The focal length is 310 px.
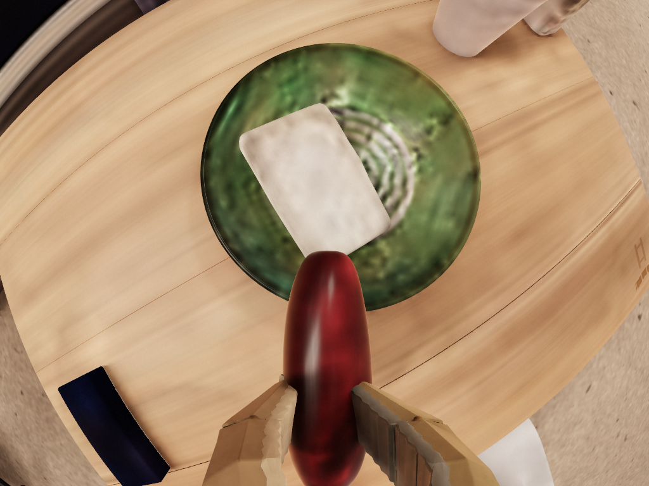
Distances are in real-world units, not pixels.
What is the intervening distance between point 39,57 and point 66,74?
0.402 feet

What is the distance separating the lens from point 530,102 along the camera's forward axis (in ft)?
0.86

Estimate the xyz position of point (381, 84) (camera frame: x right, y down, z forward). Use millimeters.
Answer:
(46, -130, 228)

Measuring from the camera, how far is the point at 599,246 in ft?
0.86

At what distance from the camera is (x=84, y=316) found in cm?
23.3

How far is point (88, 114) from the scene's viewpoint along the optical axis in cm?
24.0

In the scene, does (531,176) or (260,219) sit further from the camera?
(531,176)

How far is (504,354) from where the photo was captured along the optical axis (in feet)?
0.82

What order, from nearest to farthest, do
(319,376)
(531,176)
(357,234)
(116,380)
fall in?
(319,376) < (357,234) < (116,380) < (531,176)

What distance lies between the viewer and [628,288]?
0.26m

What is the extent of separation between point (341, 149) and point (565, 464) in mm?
1391

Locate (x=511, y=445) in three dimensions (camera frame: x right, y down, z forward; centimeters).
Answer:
(35.9, 38.8, 43.0)

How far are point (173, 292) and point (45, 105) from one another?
0.29 metres

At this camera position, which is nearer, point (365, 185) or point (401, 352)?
point (365, 185)

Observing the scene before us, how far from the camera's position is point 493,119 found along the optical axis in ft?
0.85

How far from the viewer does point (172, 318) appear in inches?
9.37

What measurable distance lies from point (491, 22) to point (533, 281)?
0.795 ft

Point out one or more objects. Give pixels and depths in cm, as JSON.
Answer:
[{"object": "dark blue eraser", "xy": [88, 391], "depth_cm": 20.3}, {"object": "white sponge", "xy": [329, 210], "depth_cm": 20.3}]
